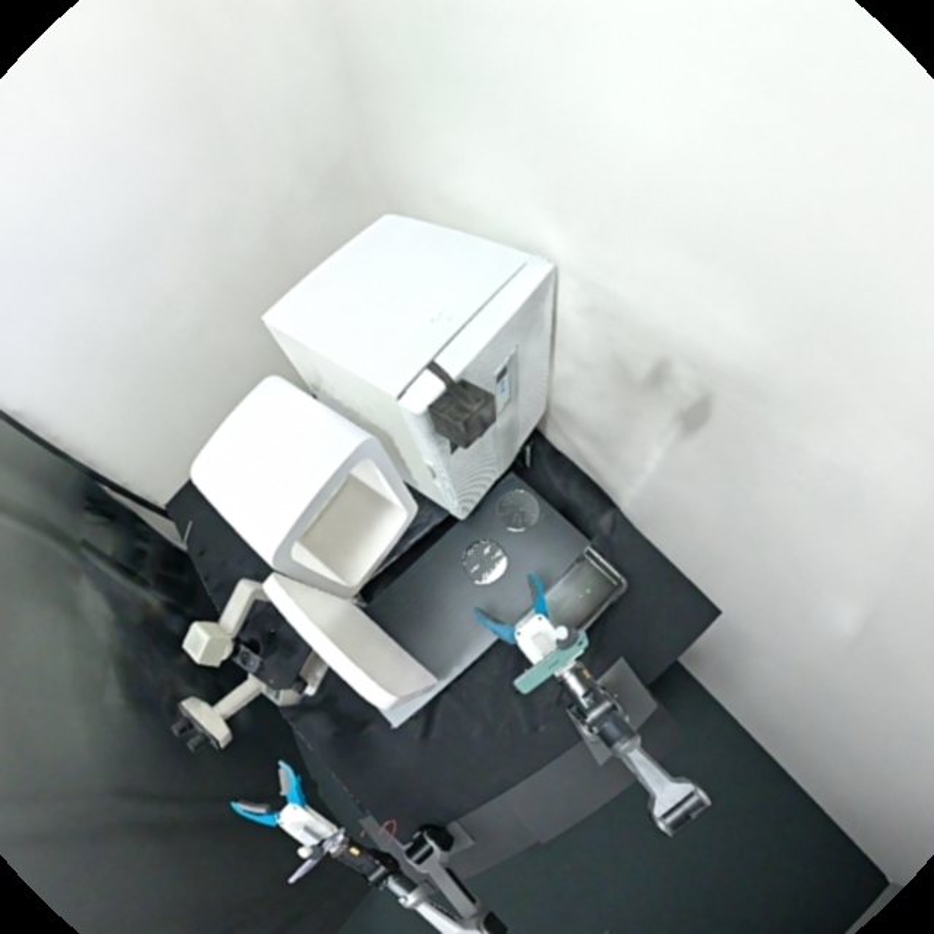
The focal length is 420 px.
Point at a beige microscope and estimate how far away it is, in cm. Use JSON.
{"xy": [285, 655], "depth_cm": 82.1}
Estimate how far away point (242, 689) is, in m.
0.781
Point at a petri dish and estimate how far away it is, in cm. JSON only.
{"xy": [491, 562], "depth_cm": 89.0}
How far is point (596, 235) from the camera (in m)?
0.502
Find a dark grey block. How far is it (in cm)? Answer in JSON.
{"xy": [458, 421], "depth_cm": 49.0}
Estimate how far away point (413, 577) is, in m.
0.897
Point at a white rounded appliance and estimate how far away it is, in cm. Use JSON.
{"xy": [326, 530], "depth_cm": 92.2}
